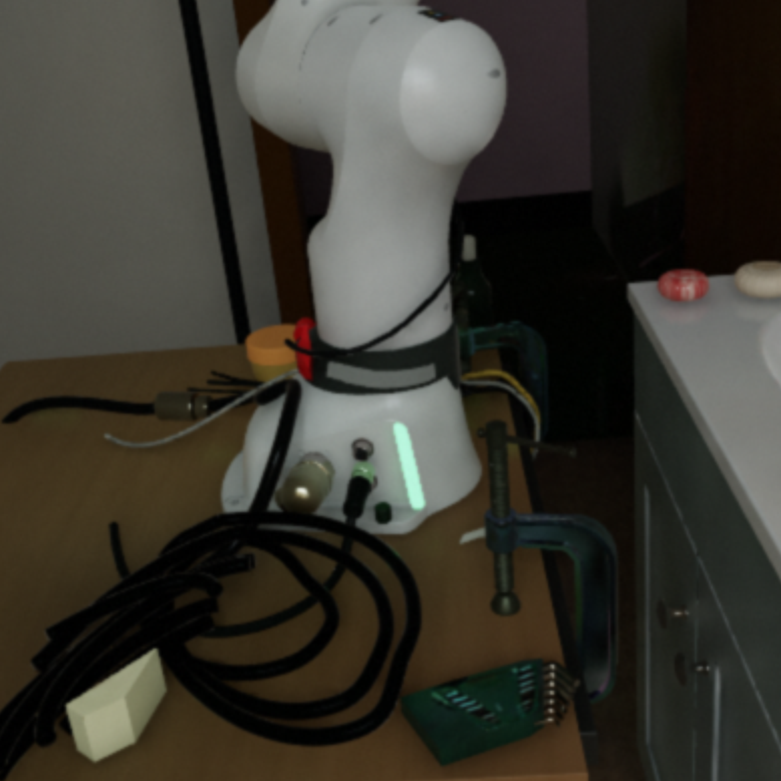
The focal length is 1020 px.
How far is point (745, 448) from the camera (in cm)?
76.7
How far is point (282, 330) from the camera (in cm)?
110.3
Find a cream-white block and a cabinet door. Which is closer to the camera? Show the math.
Cream-white block: at (123, 711), depth ≈ 60.6 cm
Cabinet door: at (665, 611), depth ≈ 97.0 cm
Comparison: 60.6 < 97.0
Answer: cream-white block
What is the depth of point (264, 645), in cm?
69.1
